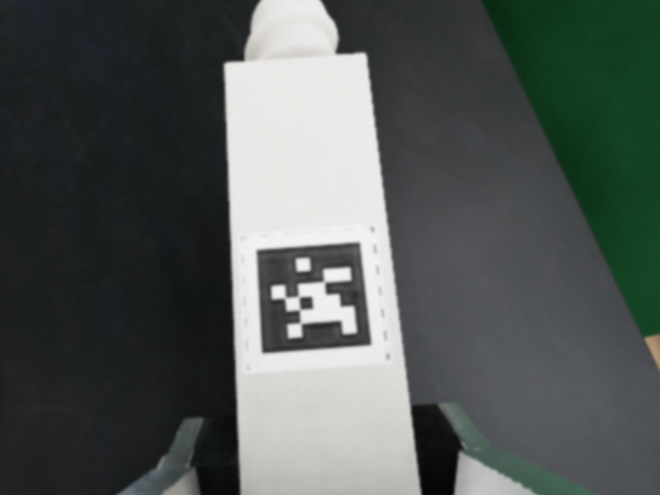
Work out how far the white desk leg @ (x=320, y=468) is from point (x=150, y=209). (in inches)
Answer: 5.7
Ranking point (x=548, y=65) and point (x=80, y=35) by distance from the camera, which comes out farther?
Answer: point (x=548, y=65)
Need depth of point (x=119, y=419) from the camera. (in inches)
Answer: 4.9
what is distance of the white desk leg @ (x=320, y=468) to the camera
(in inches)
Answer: 2.1
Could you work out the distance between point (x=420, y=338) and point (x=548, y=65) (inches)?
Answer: 19.8
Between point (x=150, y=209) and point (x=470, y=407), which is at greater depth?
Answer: point (x=150, y=209)
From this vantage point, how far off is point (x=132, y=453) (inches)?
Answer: 4.8
